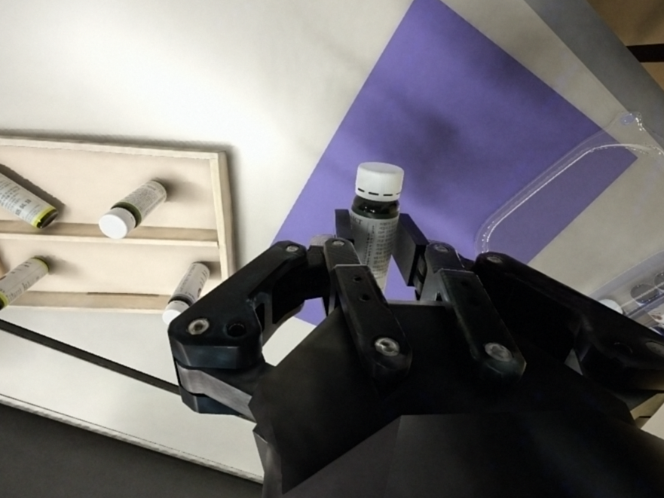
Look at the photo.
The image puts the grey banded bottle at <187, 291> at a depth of 0.290 m.
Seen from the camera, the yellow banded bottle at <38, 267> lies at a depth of 0.310 m.
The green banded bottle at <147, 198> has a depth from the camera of 0.256 m.
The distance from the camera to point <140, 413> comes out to 0.466 m.
